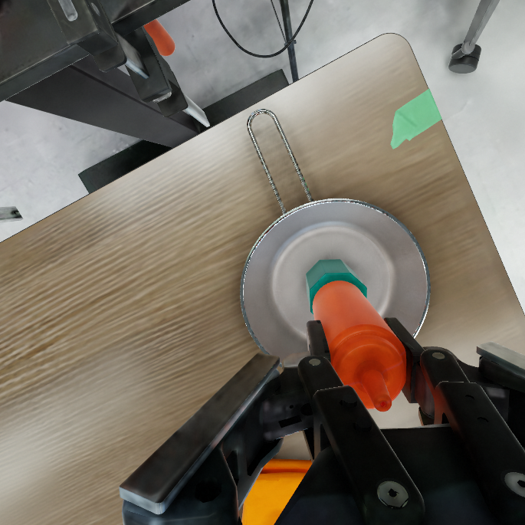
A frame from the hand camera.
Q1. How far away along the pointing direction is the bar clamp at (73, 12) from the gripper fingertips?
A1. 2.0 cm

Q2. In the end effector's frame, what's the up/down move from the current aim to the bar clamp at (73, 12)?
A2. up: 15.3 cm

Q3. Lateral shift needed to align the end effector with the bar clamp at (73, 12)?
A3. left: 13.1 cm

